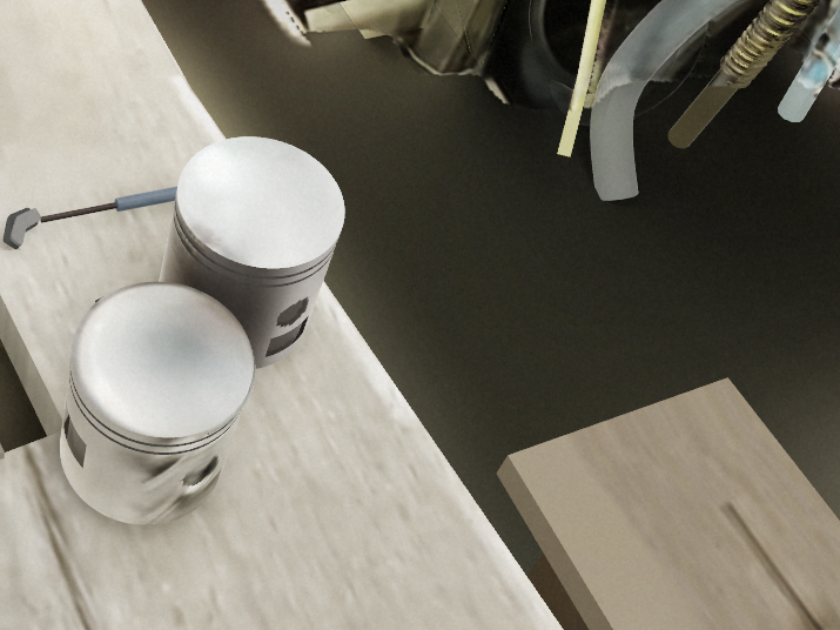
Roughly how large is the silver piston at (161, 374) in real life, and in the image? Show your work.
Actual size ≈ 9.5 cm
Opposite edges: (143, 525), (173, 283)
Apparent size = √((173 − 143)² + (525 − 283)²) = 244 px
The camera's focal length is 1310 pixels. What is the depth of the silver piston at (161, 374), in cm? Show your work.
Depth = focal length × actual size ÷ apparent size = 1310 × 9.5 ÷ 244 = 51.0 cm
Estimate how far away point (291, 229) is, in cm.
51.8
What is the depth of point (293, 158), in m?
0.546
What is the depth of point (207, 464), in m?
0.499
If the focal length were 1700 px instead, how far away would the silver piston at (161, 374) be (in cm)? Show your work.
Depth = focal length × actual size ÷ apparent size = 1700 × 9.5 ÷ 244 = 66.2 cm
